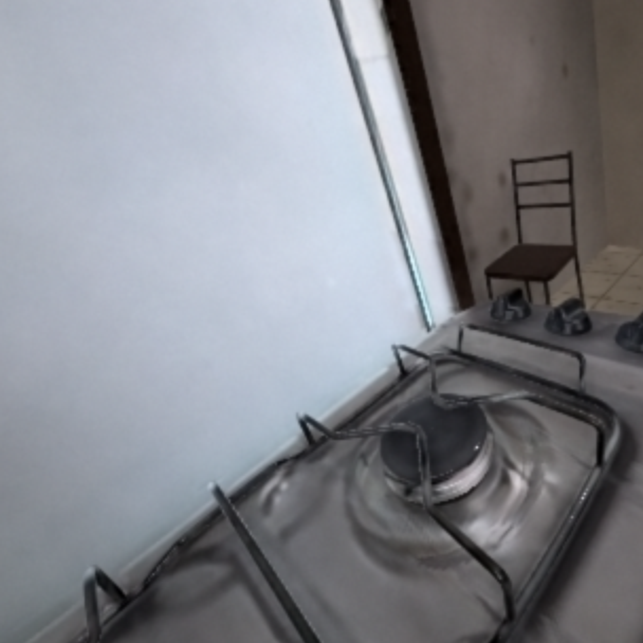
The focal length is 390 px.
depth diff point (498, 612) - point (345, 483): -12 cm
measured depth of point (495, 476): 24 cm
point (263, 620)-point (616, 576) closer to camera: point (616, 576)
